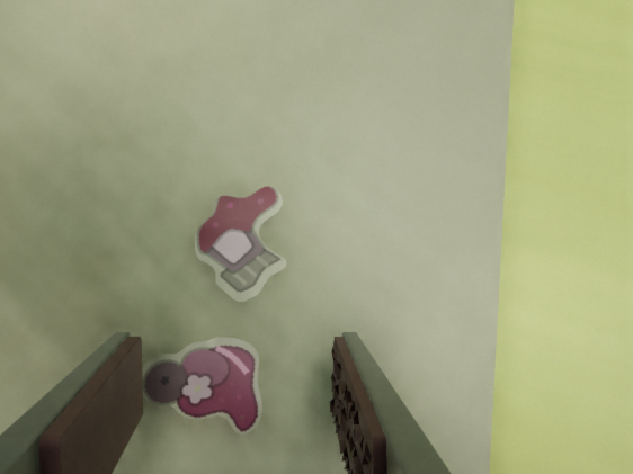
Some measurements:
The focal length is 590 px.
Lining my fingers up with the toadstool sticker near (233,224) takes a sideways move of 0.1 inches to the left.
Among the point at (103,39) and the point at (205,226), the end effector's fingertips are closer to the point at (205,226).
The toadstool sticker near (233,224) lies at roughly 6.8 inches from the camera.
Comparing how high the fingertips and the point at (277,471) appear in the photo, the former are higher.
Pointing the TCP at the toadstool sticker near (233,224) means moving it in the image up.
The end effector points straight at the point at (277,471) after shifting 0.4 inches to the right and 1.3 inches down.
